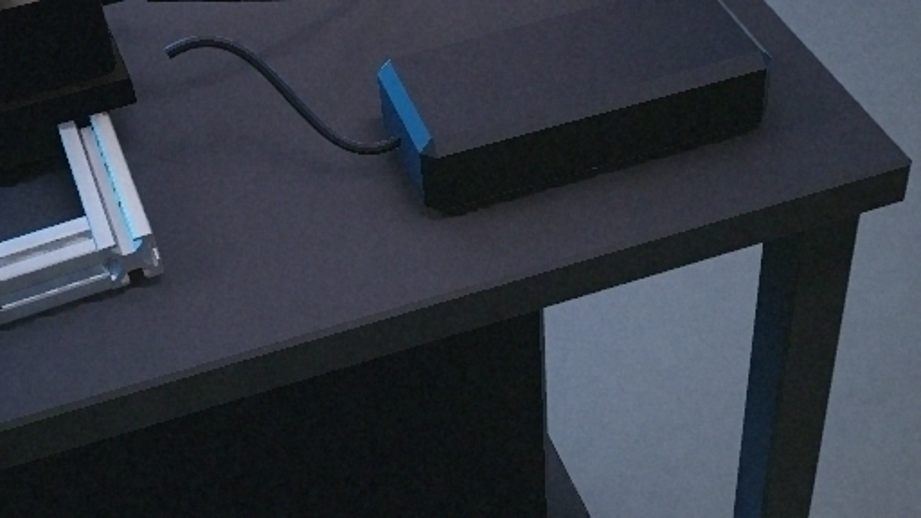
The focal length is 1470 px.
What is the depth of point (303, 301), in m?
0.518
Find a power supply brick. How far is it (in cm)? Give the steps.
Location: (535, 107)
Endpoints: (401, 139), (756, 40)
Size in pixels = sqrt((756 - 401)**2 + (139 - 40)**2) = 369 px
Physical size ~ 14.0 cm
Distance from the camera = focal length * physical size / size in pixels = 1470 * 14.0 / 369 = 55.8 cm
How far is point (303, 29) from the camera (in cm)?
63.9
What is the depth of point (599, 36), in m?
0.561
